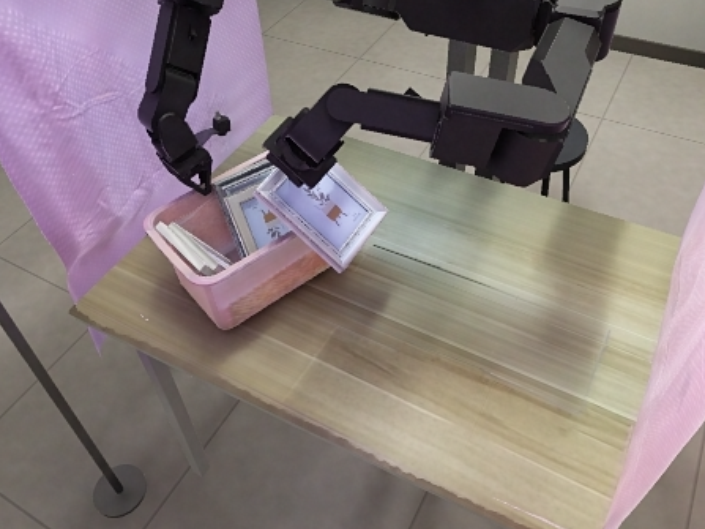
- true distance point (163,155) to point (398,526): 112cm.
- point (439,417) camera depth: 107cm.
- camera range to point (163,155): 111cm.
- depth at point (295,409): 109cm.
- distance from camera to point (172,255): 110cm.
